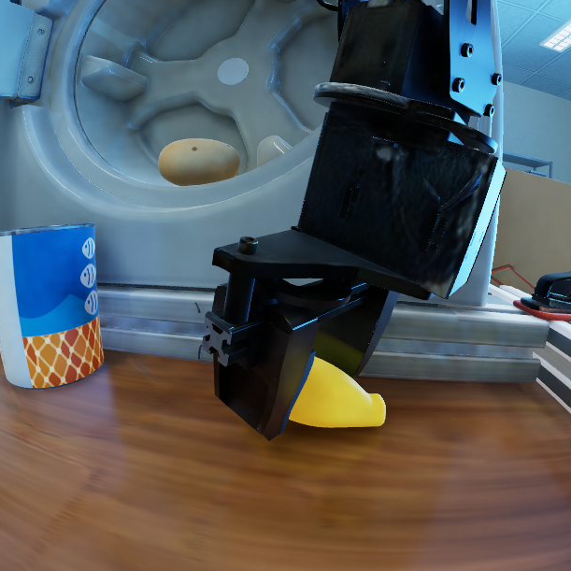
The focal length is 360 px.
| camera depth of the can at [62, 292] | 0.154 m |
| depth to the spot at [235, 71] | 0.280 m |
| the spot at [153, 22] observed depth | 0.280 m |
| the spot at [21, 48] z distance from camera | 0.179 m |
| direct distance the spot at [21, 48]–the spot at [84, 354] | 0.236 m |
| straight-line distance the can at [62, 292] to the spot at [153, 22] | 0.296 m |
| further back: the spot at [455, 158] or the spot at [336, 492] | The spot at [336, 492] |
